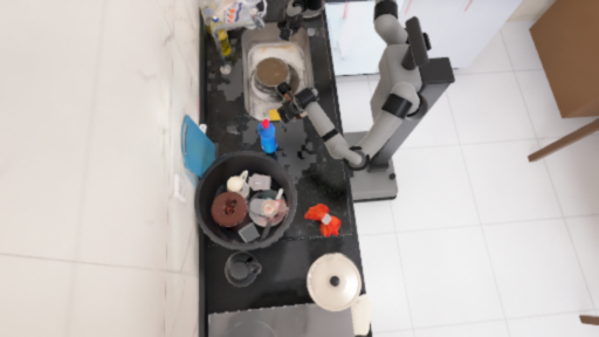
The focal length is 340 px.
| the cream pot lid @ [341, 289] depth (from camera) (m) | 1.15 |
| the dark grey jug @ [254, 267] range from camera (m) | 1.21 |
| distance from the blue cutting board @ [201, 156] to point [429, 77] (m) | 0.93 |
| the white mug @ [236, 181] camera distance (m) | 1.36 |
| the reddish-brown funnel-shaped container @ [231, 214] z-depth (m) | 1.26 |
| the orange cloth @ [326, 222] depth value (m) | 1.38 |
